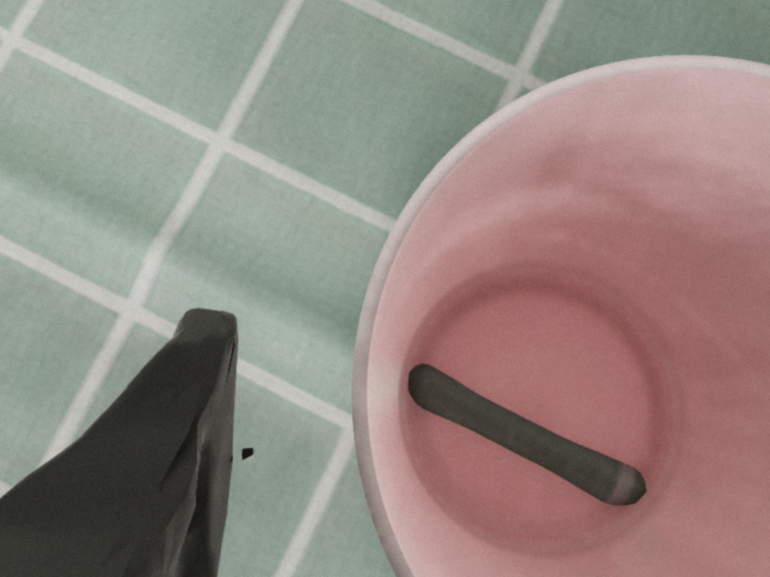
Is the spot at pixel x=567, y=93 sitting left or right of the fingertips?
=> Left
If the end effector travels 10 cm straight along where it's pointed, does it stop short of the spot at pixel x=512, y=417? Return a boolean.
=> False
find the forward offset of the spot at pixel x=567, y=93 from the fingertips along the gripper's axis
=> Roughly 7 mm
